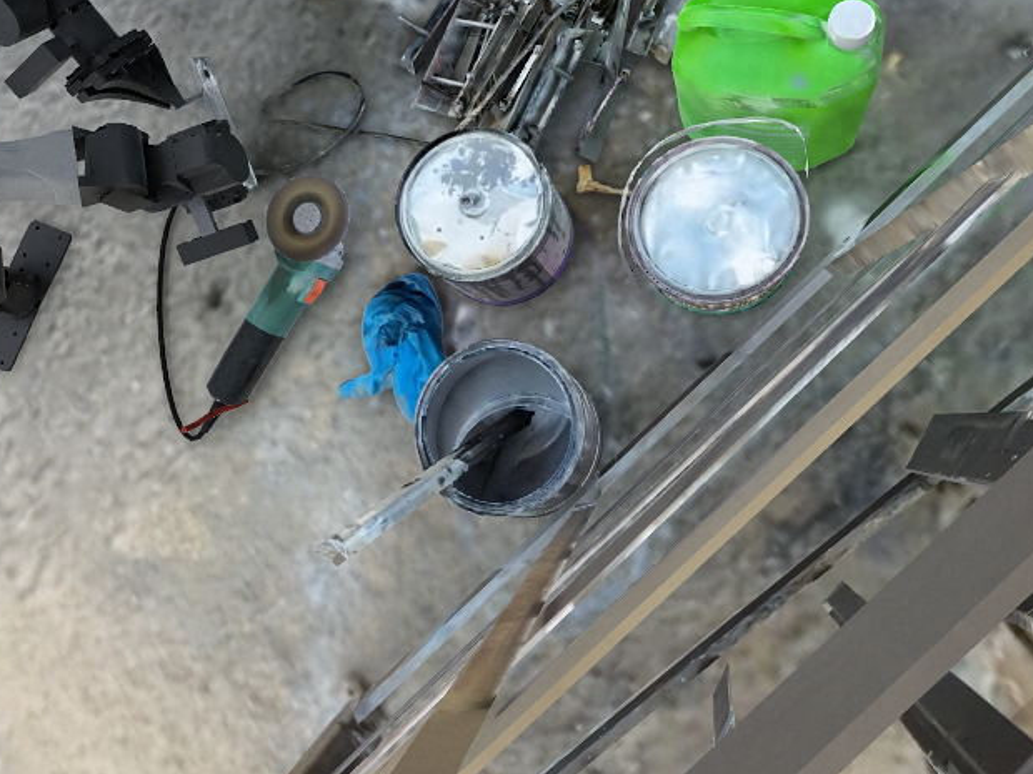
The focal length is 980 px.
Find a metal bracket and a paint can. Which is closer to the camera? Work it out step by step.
Metal bracket: pixel (510, 7), depth ≈ 118.2 cm
Paint can: pixel (742, 297), depth ≈ 92.5 cm
Comparison: 92.5 < 118.2
Answer: paint can
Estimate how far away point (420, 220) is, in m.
1.028
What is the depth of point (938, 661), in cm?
15.0
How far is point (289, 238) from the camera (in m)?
1.144
